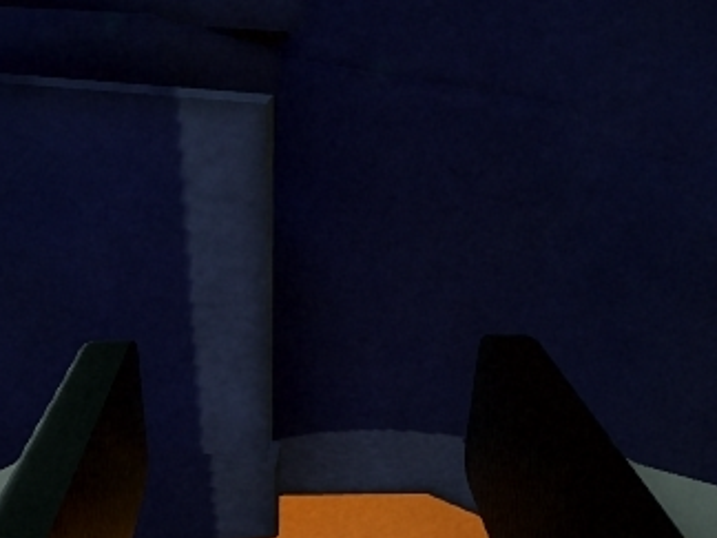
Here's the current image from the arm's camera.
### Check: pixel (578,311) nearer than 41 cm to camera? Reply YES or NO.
YES

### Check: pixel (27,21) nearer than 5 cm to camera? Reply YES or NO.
NO

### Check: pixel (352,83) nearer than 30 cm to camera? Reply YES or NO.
YES

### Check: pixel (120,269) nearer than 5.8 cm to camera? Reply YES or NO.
NO

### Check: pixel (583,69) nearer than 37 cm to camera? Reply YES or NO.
YES

